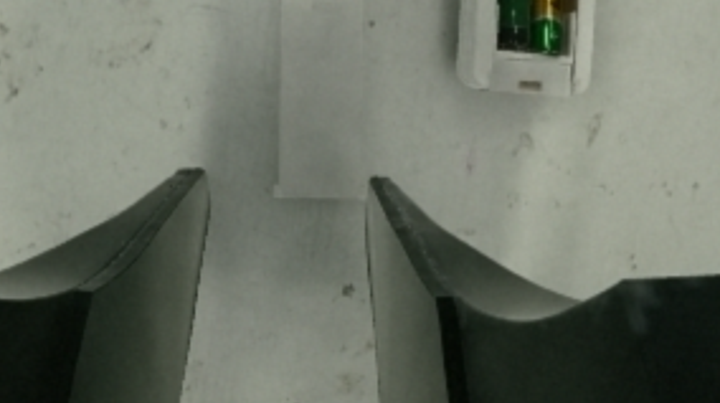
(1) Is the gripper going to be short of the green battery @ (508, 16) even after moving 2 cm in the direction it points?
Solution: yes
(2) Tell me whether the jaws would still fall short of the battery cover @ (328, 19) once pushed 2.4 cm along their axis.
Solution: yes
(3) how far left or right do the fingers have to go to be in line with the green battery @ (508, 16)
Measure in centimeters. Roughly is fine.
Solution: right 6
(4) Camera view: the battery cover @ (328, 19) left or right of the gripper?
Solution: right
